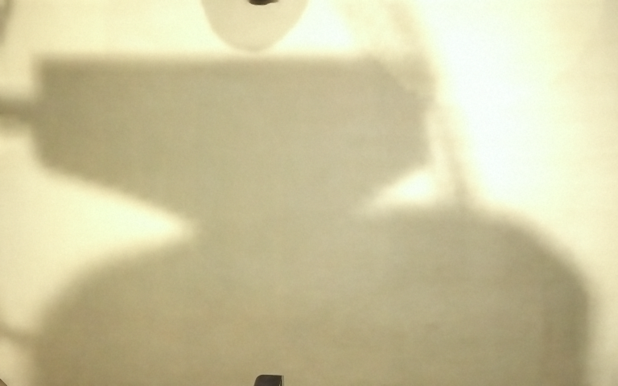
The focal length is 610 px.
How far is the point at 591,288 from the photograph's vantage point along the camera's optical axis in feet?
0.816

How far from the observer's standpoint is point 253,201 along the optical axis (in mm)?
249

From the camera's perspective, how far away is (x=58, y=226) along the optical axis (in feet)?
0.828

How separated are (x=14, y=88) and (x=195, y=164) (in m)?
0.080

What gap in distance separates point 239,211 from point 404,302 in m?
0.078

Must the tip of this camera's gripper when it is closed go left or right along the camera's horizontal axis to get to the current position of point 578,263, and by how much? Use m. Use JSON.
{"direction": "right", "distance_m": 0.073}

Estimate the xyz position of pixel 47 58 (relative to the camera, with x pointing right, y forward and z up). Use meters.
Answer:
(-0.106, 0.246, 0.055)

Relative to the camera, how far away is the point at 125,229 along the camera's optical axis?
25.2 centimetres

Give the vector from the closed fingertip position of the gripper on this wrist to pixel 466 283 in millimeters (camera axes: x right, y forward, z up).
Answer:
(28, 88, 16)

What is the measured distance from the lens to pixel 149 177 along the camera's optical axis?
0.250m

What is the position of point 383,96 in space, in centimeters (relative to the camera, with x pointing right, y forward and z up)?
(3.0, 24.4, 3.9)

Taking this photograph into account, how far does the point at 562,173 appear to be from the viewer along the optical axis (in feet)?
0.804

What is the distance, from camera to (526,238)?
24.8 cm

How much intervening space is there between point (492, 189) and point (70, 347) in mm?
188

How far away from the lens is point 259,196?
0.249 meters

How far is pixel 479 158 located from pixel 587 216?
0.163 ft

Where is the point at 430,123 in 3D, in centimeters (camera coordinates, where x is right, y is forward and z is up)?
(4.9, 24.5, 2.8)

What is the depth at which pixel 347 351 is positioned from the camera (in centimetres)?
25.4

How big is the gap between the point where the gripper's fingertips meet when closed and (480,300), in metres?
0.095

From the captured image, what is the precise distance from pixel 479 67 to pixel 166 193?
0.136 m

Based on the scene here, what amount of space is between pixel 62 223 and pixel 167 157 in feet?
0.172

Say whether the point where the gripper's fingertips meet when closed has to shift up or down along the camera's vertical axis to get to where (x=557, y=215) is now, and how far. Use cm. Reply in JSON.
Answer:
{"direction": "up", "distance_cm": 4.4}
